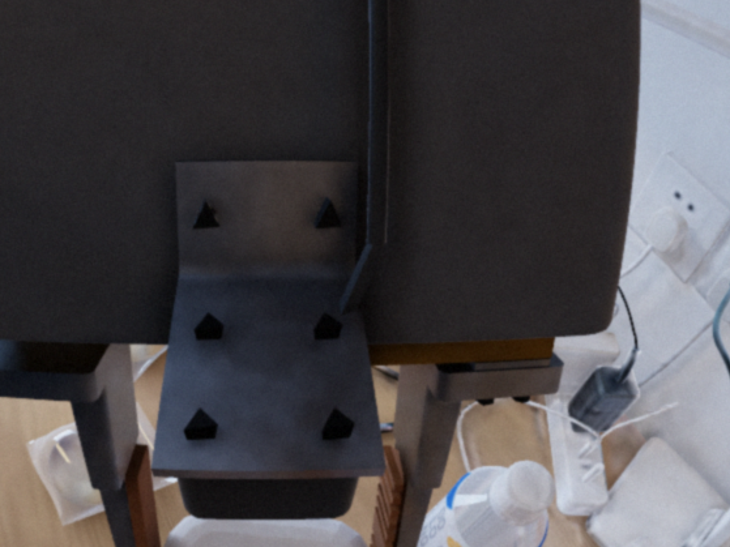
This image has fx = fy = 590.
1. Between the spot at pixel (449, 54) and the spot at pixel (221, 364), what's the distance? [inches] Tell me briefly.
Roughly 2.2 inches.
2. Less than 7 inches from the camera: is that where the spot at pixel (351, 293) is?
yes
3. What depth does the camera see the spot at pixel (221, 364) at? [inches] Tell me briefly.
2.9 inches, roughly.
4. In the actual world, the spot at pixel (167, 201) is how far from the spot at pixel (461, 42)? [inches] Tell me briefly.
Roughly 2.0 inches.
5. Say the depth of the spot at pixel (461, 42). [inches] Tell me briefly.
It's about 3.3 inches away.
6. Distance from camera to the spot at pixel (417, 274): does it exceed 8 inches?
no
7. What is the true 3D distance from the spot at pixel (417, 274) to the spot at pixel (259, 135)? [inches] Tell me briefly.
They're about 1.3 inches apart.
